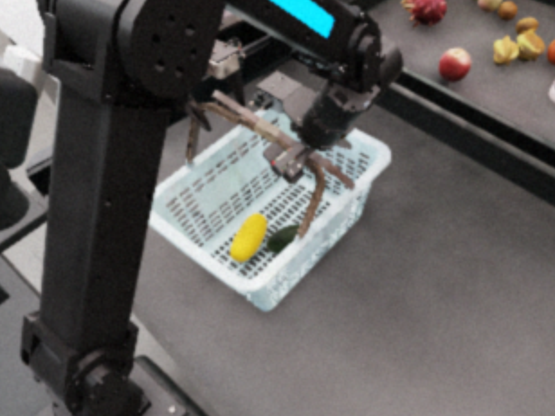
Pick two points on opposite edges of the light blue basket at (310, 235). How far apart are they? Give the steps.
Actual span ≈ 34.1 cm
Edges: (186, 151), (340, 236)
Apparent span = √((340 − 186)² + (236 − 151)²) = 176 px
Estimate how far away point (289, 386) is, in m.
0.753
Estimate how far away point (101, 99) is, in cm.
22.6
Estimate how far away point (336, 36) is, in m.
0.380
